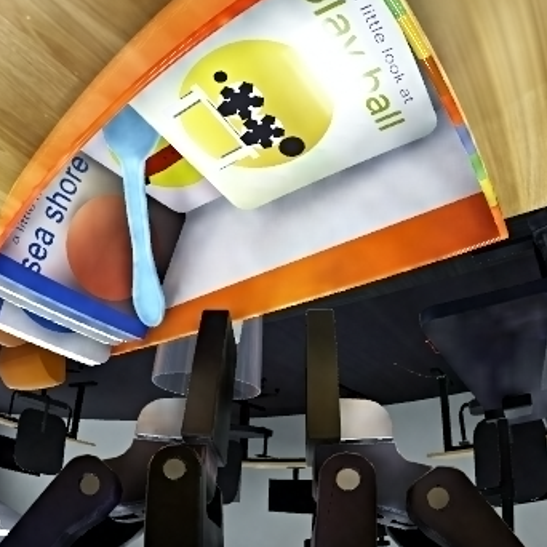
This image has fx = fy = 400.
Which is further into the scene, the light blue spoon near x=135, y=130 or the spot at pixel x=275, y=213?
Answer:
the spot at pixel x=275, y=213
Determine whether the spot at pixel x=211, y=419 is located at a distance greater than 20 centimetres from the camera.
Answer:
no
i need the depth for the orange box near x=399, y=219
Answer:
14.8 centimetres
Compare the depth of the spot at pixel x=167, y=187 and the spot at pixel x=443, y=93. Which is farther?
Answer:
the spot at pixel x=167, y=187
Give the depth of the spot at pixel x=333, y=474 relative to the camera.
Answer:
7.2 centimetres
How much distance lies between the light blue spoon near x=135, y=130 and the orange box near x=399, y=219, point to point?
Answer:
12.4 centimetres
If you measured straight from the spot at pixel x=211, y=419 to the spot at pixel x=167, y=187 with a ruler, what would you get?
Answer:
17.3 centimetres
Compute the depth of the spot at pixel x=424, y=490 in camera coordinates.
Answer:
6.7 centimetres
